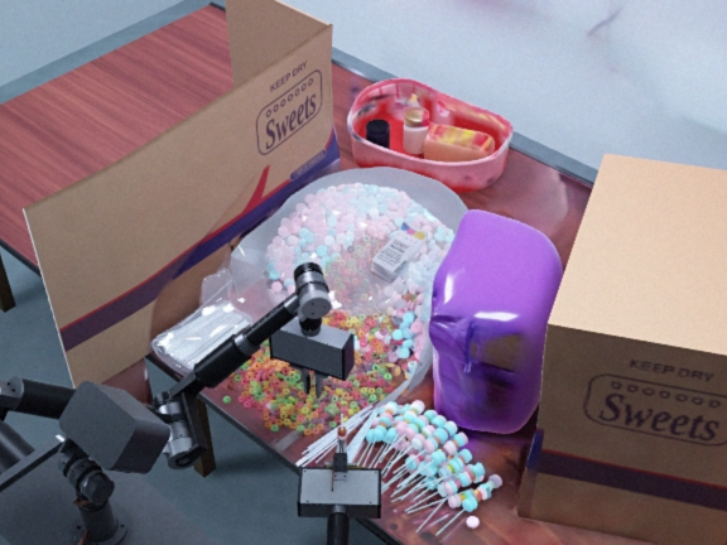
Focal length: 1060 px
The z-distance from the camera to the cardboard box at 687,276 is 6 feet.
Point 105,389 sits 4 feet from the camera.
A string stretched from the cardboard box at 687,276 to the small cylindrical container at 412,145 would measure 4 feet.
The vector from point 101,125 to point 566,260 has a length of 5 feet.
